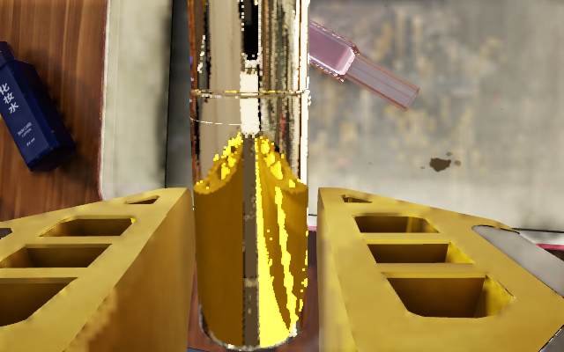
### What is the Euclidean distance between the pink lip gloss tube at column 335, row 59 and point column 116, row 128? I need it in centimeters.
11.3 cm

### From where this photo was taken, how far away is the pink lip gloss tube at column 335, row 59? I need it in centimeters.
23.5 cm

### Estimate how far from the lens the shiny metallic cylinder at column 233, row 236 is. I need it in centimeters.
8.1 cm

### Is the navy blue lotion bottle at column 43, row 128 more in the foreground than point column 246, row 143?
no

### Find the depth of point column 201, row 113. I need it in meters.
0.079 m

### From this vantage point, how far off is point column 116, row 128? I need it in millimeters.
242 mm

